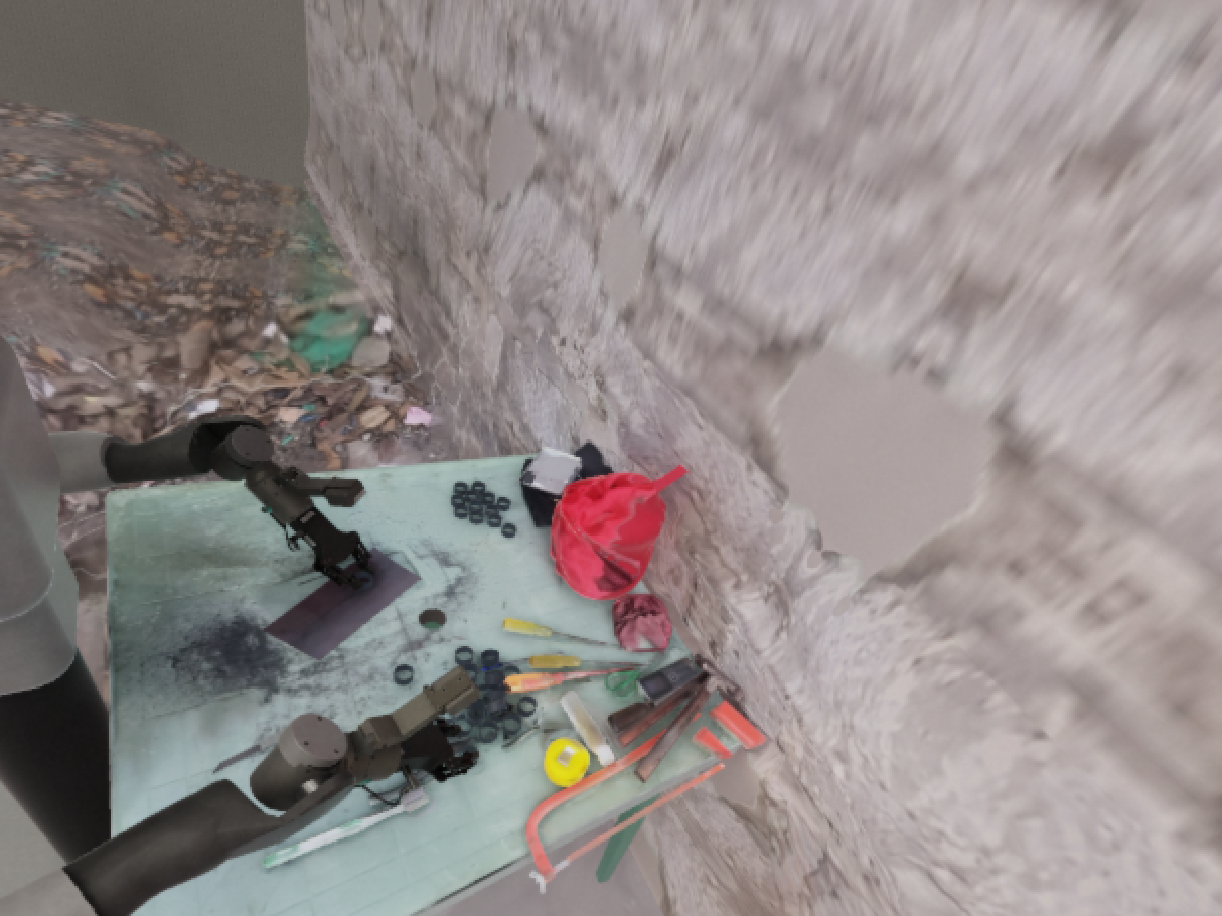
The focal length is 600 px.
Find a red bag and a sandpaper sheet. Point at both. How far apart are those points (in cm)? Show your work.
Red bag: at (617, 518), depth ≈ 104.4 cm
Sandpaper sheet: at (339, 615), depth ≈ 98.9 cm
Difference across the image ≈ 48.1 cm
Depth difference = 104.4 - 98.9 = 5.5 cm
Total distance = sqrt(difference across the image^2 + depth difference^2) = sqrt(48.1^2 + 5.5^2) = 48.4 cm
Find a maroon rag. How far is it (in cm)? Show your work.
Location: (637, 631)
Edges: (612, 623), (672, 623)
Size in the image = 672 - 612 = 60 px
Real size ≈ 11.8 cm
Depth = focal length * real size / size in the image = 600 * 11.8 / 60 = 118.0 cm
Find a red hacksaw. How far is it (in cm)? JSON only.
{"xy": [552, 804], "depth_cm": 86.1}
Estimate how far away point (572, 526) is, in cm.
107.1
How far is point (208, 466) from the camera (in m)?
0.92
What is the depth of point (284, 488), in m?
0.94
